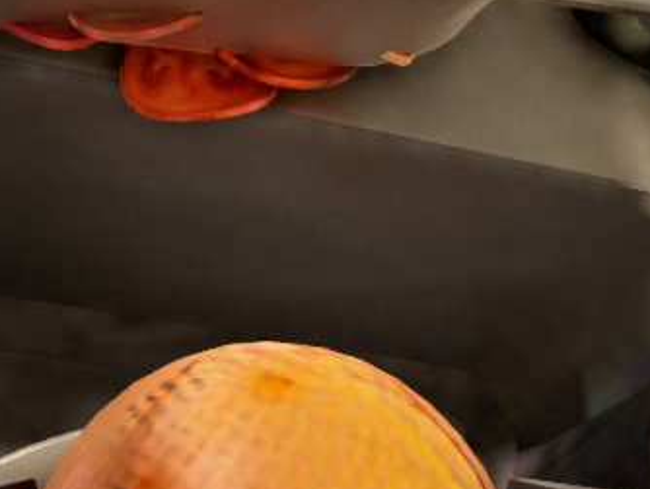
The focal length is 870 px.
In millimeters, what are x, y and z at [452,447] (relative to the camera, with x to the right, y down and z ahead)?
(16, 26, 113)

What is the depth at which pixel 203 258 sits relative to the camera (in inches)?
17.12

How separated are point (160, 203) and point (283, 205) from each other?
5.5 centimetres

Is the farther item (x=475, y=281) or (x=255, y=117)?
(x=475, y=281)

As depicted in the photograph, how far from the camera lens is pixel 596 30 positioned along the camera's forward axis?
0.371m

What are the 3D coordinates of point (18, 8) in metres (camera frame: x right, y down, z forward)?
(-0.097, -0.074, 0.268)

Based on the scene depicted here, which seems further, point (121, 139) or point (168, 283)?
point (168, 283)

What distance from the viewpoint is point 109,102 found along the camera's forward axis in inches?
12.32

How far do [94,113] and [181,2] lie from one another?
0.073 metres

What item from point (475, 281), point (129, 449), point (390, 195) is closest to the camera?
point (129, 449)

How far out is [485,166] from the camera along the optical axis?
0.342 m

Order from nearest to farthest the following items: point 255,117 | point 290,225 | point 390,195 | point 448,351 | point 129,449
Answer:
point 129,449, point 255,117, point 390,195, point 290,225, point 448,351

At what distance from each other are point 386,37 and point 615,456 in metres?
0.273

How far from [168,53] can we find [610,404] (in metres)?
0.303

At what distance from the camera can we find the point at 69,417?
0.481 meters

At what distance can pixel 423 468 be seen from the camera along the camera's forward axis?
107mm

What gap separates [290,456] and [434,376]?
0.449 metres

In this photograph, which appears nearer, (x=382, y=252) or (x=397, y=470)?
(x=397, y=470)

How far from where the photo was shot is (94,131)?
0.332 meters

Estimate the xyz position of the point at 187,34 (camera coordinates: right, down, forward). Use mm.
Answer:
(-46, -70, 286)

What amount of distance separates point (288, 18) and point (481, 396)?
1.089 ft

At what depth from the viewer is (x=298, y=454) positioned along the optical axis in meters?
0.101

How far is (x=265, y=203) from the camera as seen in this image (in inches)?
14.90
